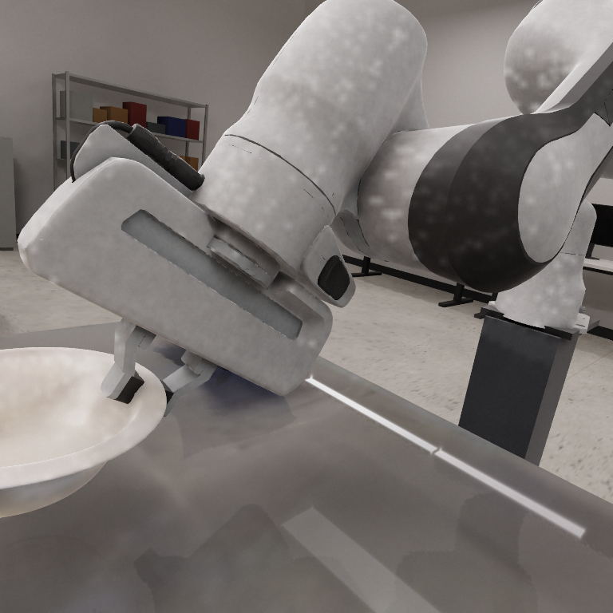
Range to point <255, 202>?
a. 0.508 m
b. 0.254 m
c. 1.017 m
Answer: b.
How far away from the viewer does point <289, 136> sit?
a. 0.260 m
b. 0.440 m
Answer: a.
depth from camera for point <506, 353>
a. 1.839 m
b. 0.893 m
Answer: b.
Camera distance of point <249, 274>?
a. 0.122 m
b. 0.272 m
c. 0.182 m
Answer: b.
